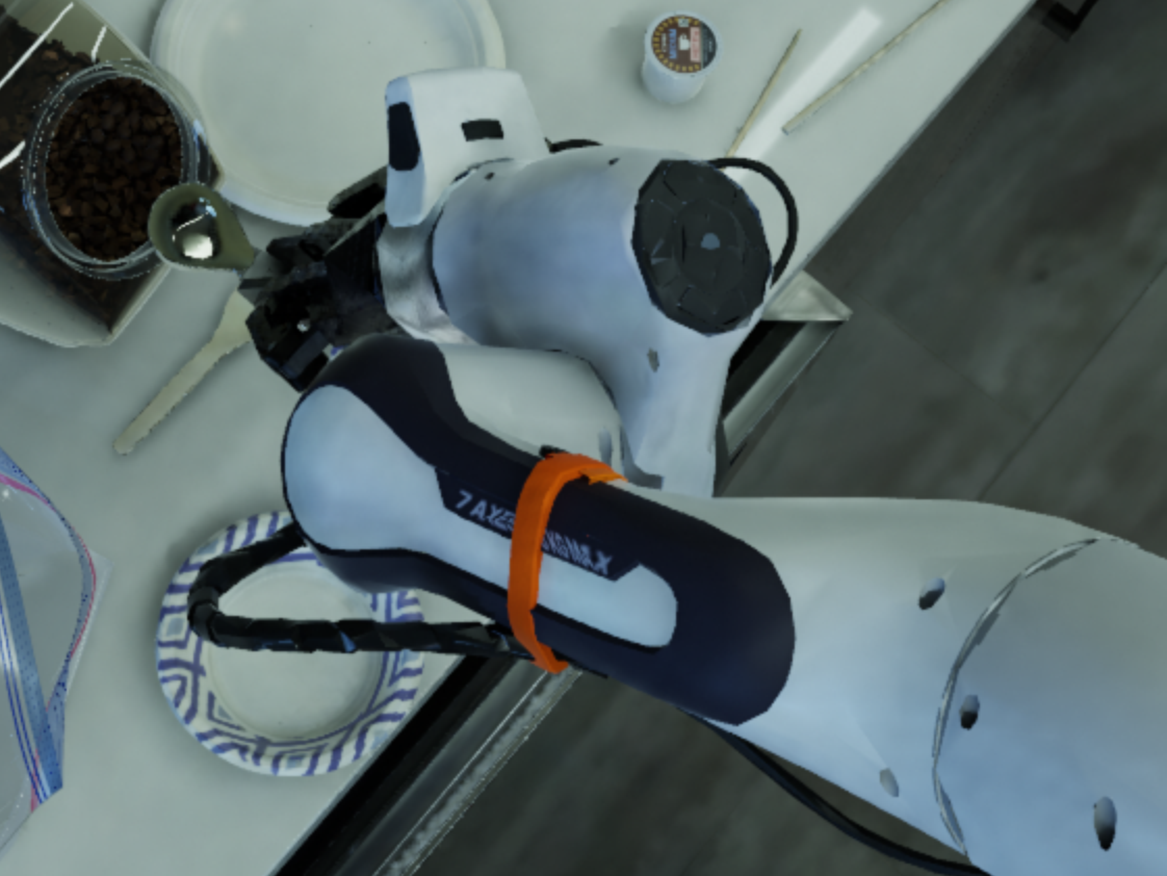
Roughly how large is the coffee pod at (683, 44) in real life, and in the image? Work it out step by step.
Real span ≈ 5.9 cm
Opposite edges: (680, 101), (686, 10)
Apparent span = sqrt((686 - 680)^2 + (101 - 10)^2) = 91 px
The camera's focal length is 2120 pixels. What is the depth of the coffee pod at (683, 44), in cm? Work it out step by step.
Distance = focal length * real span / apparent span = 2120 * 5.9 / 91 = 137.5 cm
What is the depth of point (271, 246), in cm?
111.4
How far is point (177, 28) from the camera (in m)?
1.355
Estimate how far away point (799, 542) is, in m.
0.671
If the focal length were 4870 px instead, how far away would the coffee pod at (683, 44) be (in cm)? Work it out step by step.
Distance = focal length * real span / apparent span = 4870 * 5.9 / 91 = 315.7 cm
